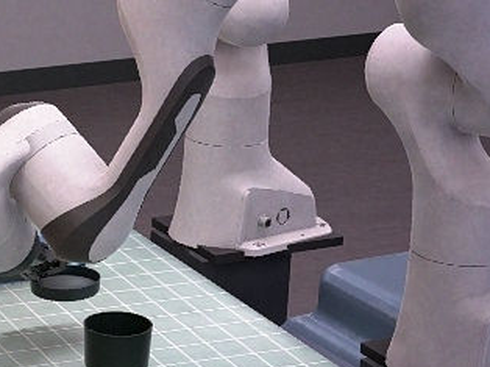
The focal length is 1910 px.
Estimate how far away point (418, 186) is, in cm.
209.2
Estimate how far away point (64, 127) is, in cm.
195.1
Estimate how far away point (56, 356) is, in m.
2.194
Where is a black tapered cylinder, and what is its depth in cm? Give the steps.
Location: (125, 353)
Edge pixels: (84, 349), (149, 349)
Size in the image = 149 - 84 = 65 px
Actual size: about 7.2 cm
Depth = focal length * actual size / size in the image = 1910 * 7.2 / 65 = 211.6 cm
